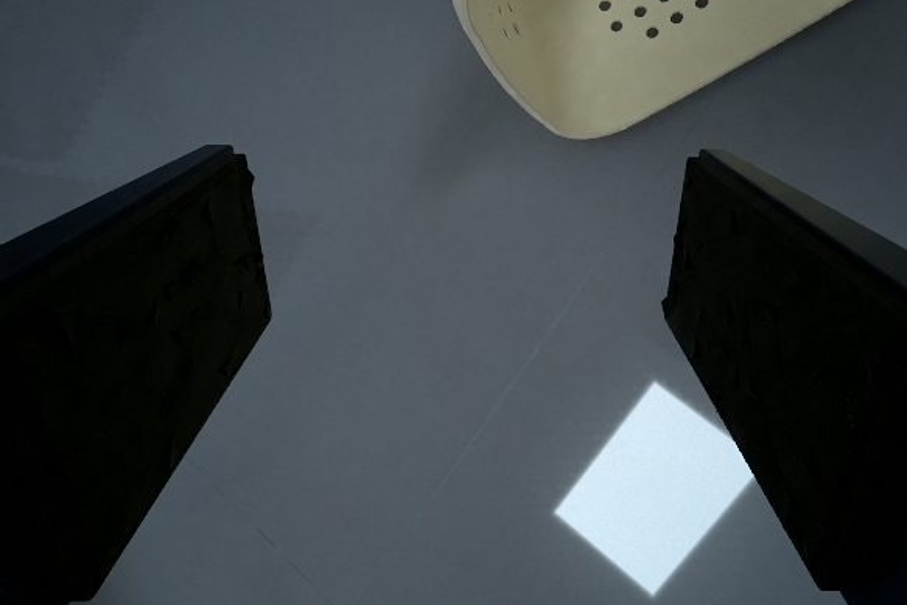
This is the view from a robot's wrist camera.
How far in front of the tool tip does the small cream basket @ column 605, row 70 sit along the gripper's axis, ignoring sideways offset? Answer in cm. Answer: 22.9 cm
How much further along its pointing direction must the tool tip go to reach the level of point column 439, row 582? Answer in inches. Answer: 6.2 in
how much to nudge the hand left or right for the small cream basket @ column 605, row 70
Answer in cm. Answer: right 6.2 cm
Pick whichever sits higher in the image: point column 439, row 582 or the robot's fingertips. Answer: the robot's fingertips
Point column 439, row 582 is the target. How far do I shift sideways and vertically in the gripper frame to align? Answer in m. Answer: left 0.024 m / down 0.259 m
